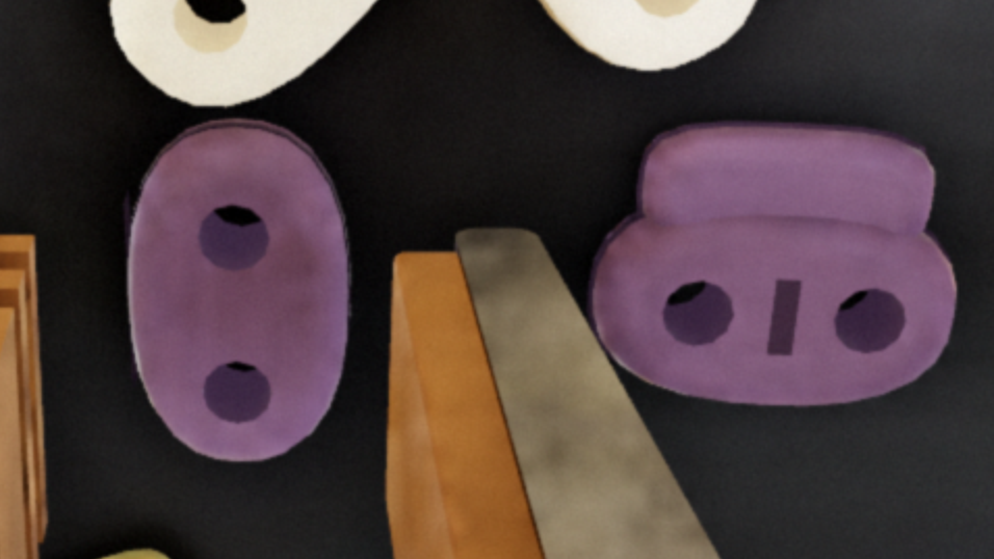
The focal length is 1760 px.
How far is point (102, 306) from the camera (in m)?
0.102
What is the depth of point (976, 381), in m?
0.104
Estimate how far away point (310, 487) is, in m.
0.107
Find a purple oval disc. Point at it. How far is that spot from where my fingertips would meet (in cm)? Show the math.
Where the fingertips would meet: pixel (216, 374), depth ~ 8.8 cm
Purple oval disc: pixel (267, 283), depth ~ 9.4 cm
Forward = object depth - fingertip depth = 9.4 - 8.8 = 0.6 cm
Right of the fingertips ~ 0.3 cm
Down from the fingertips ~ -0.4 cm
Total distance = sqrt(forward**2 + right**2 + down**2) = sqrt(0.6**2 + 0.3**2 + (-0.4)**2) = 0.8 cm
